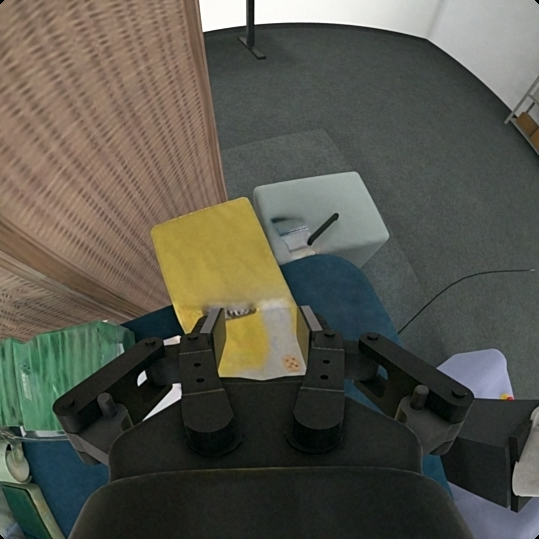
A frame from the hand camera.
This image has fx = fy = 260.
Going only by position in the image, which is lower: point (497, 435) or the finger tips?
point (497, 435)

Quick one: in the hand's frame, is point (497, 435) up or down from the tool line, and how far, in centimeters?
down by 24.7

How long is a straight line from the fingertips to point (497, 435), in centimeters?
44.7

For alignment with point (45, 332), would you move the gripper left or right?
left

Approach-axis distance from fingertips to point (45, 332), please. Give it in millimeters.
25

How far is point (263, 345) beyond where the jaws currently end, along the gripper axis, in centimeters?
4.3

